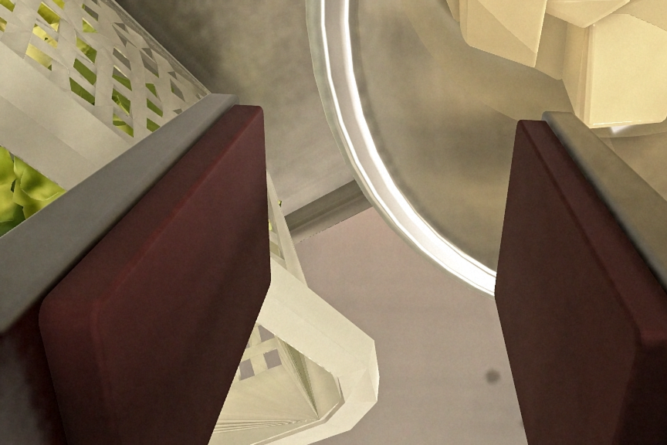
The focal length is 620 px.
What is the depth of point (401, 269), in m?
0.524
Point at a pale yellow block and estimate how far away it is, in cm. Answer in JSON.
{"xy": [610, 84], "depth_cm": 18.4}
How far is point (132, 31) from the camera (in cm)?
20.1
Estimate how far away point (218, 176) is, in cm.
5.3
